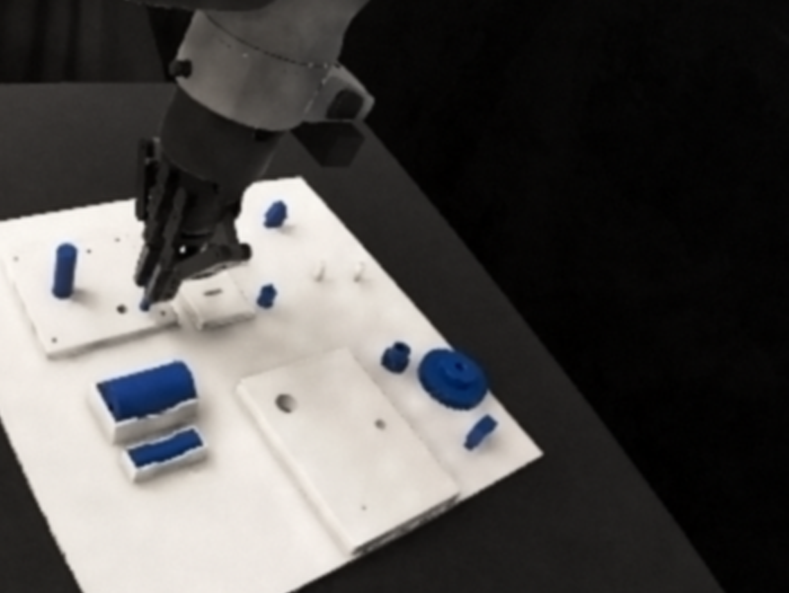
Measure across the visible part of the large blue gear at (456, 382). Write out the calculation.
Physical size ≈ 6.1 cm
Opposite edges: (421, 359), (482, 399)
Size in the image = √((482 - 421)² + (399 - 359)²) = 73 px
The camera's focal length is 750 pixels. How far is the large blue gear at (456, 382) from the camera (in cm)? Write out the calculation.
Distance from the camera = focal length · physical size / size in the image = 750 · 6.1 / 73 = 62.7 cm
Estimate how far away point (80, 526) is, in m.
0.421
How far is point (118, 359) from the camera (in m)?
0.519
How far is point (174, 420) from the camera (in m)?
0.497
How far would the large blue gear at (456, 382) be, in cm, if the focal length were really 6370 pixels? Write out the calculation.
Distance from the camera = focal length · physical size / size in the image = 6370 · 6.1 / 73 = 532.3 cm
